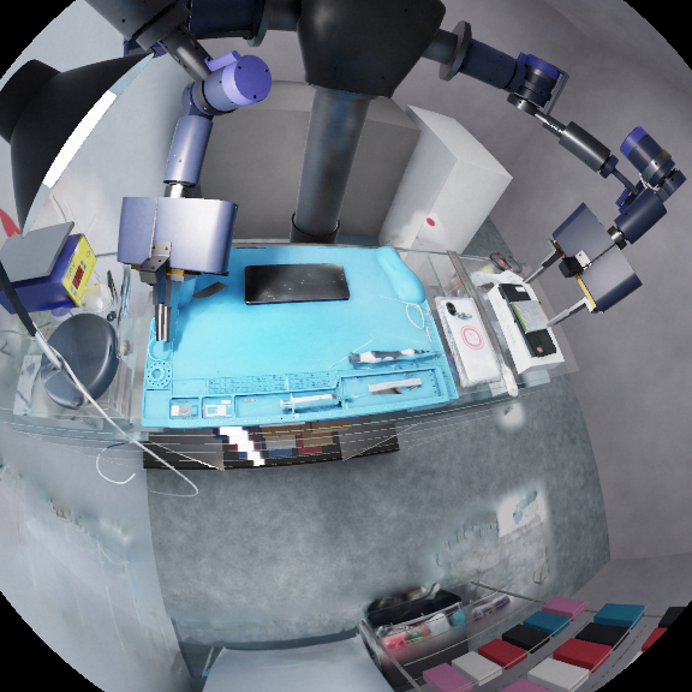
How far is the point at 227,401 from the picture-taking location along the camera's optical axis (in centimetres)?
35.1

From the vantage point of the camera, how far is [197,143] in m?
0.259

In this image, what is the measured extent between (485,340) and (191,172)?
1.663 ft

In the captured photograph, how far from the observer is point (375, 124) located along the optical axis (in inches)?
55.39

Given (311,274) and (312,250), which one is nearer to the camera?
(311,274)

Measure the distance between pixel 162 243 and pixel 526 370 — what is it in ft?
1.933

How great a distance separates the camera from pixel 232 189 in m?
1.663

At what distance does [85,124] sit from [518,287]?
658 mm

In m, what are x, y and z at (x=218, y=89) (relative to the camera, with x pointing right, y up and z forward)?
(-0.135, 0.264, 0.207)

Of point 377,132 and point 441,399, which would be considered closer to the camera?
point 441,399

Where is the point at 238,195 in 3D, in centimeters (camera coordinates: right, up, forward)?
(-71.9, 99.4, 171.7)

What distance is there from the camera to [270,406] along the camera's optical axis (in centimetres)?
36.4

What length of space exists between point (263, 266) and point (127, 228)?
22.2cm

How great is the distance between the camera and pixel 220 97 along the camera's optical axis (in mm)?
218

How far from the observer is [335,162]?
64.9 centimetres

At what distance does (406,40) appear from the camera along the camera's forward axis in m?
0.350

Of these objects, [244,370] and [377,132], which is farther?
[377,132]
